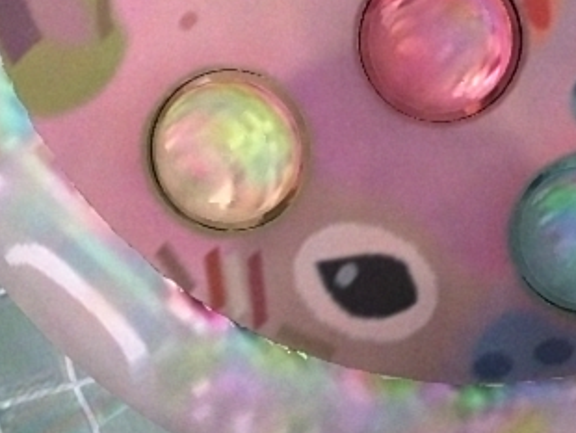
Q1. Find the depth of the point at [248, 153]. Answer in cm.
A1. 10.5

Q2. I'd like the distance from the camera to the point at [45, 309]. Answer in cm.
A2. 12.7

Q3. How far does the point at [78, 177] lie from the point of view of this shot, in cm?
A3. 11.7

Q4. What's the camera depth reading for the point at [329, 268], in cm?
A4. 11.3

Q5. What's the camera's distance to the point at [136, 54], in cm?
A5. 11.3

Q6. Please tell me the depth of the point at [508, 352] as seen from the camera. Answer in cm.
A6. 11.0

